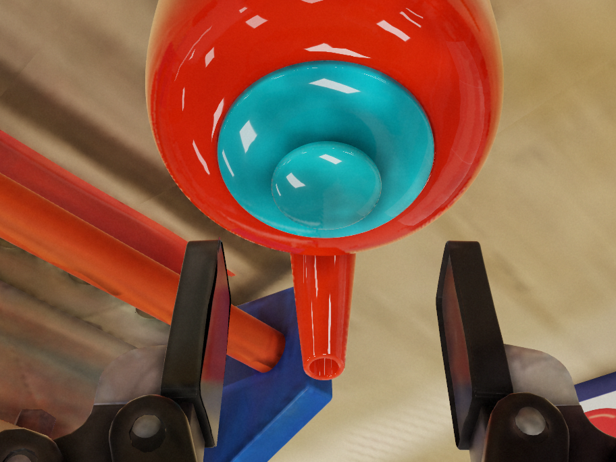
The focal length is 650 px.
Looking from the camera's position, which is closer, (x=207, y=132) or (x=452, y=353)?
(x=452, y=353)

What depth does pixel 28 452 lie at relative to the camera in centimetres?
9.9

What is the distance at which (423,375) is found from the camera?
16.25 inches

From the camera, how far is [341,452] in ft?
1.59

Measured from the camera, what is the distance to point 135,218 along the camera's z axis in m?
0.32

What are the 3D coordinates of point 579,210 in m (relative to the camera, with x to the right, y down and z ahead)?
(0.132, -0.010, 0.313)

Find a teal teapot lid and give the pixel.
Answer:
(329, 129)

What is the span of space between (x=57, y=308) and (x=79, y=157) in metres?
0.10

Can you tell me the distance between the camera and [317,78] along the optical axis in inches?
5.89

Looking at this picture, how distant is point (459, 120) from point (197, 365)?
3.61 inches

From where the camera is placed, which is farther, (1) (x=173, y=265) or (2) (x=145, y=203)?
(1) (x=173, y=265)

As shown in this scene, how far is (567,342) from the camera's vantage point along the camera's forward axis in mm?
388

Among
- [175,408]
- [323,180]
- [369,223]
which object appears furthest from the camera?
[369,223]

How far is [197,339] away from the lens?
116 millimetres

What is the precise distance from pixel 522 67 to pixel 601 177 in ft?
0.25

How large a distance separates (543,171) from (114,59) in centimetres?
19.4

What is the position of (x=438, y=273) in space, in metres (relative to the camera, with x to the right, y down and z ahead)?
(0.070, 0.023, 0.345)

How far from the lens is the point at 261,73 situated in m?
0.15
